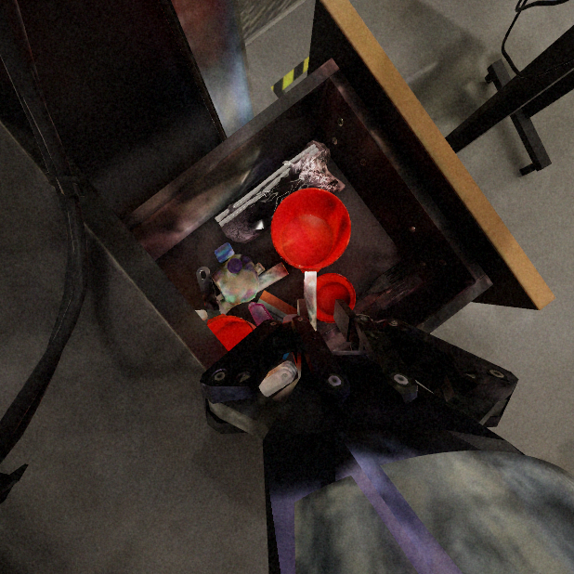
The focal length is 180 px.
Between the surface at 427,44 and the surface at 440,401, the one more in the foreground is the surface at 440,401.
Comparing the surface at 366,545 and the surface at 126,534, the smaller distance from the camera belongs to the surface at 366,545.
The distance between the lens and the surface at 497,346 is 99.8 centimetres.
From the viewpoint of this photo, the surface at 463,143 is 55.9 centimetres away.
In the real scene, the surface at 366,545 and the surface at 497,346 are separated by 156.1 centimetres, point to point.
